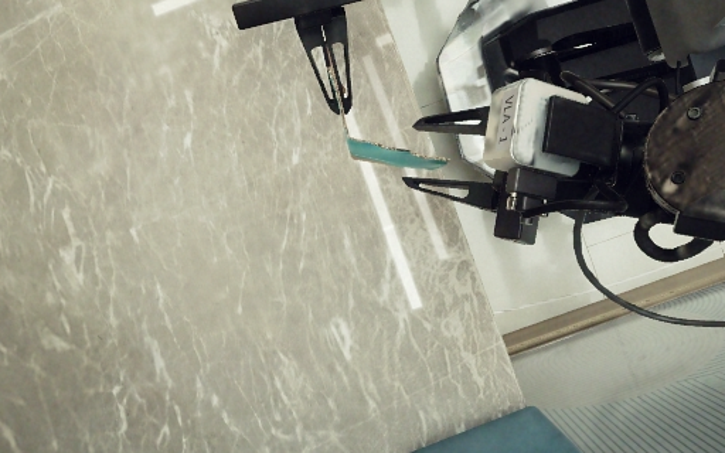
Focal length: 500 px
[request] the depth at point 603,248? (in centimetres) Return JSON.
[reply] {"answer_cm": 132.3}
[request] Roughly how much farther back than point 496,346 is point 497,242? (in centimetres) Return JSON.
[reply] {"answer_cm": 85.7}
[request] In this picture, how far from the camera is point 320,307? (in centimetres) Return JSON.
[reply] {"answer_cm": 47.5}
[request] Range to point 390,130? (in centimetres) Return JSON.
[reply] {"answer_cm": 46.9}
